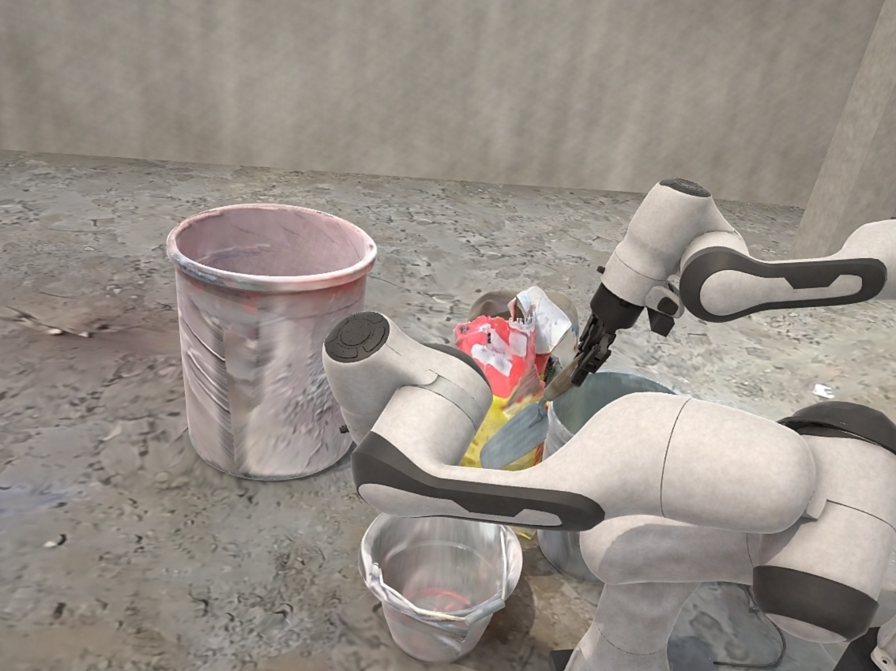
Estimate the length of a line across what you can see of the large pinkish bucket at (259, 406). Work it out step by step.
Real span ≈ 66.1 cm
Edge pixels: (272, 203), (272, 480)
Apparent span = 480 - 203 = 277 px
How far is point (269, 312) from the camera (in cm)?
147.4
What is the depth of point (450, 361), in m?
0.756
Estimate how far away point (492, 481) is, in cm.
66.6
